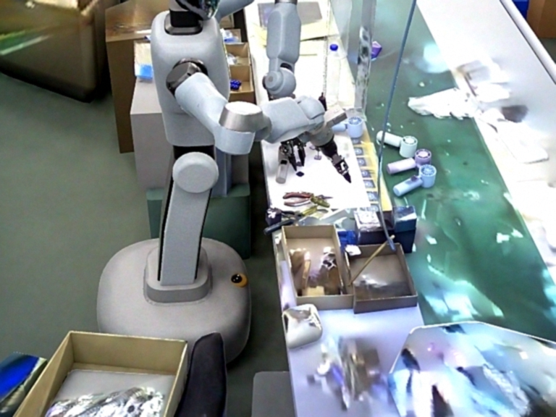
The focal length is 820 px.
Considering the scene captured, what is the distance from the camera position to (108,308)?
9.619 feet

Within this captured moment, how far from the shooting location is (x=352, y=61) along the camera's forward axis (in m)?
3.335

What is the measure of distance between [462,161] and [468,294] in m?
0.644

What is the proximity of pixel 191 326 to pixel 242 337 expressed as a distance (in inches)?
8.35

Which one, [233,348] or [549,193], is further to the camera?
[233,348]

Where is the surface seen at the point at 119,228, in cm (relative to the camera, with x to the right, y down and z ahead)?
(-70.2, 8.8, 364.7)

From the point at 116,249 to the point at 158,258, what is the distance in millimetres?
728

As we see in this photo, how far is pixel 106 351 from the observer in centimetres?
237.7

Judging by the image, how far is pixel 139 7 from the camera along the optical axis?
390.6 centimetres

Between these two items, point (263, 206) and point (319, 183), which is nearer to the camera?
point (319, 183)

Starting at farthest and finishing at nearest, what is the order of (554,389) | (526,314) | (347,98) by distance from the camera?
(347,98) > (526,314) > (554,389)

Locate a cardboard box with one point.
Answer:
(330, 276)

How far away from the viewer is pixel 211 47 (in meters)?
2.313

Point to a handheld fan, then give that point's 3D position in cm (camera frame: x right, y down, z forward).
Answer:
(399,190), at (39.3, -5.9, 264.9)

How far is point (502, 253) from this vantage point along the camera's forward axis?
2472 mm

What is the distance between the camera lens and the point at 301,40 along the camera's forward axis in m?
3.434

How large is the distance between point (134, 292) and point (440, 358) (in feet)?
4.194

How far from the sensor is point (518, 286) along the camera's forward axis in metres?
2.368

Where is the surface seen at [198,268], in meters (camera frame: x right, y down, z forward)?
(-0.287, 0.216, 2.976)
